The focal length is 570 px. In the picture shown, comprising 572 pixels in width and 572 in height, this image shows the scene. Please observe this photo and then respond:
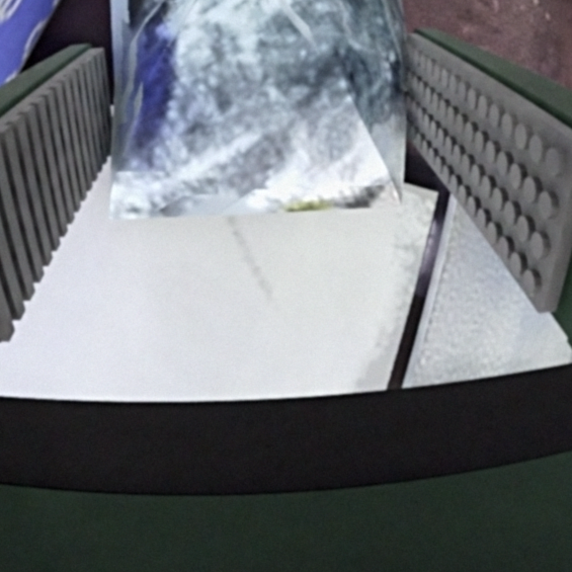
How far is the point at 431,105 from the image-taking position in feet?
0.319

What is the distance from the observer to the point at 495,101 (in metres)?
0.070

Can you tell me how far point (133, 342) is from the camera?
0.162 meters

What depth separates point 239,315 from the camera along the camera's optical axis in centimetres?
16.9

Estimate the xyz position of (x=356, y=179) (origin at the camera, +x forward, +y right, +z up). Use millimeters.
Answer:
(104, 13, 20)

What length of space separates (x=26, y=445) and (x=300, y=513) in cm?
1.2

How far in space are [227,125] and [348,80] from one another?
0.076 feet

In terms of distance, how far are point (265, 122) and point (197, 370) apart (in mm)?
92

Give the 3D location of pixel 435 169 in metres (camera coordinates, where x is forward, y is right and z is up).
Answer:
(0.099, 0.027, 0.021)

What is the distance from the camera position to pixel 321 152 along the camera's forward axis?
0.327 feet

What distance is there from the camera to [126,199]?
4.05 inches

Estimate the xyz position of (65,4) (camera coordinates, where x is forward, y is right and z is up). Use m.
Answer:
(0.154, -0.071, 0.088)

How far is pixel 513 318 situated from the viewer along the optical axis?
187 mm

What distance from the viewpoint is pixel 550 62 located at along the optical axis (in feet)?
0.640

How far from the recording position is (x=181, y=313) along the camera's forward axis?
16.5cm
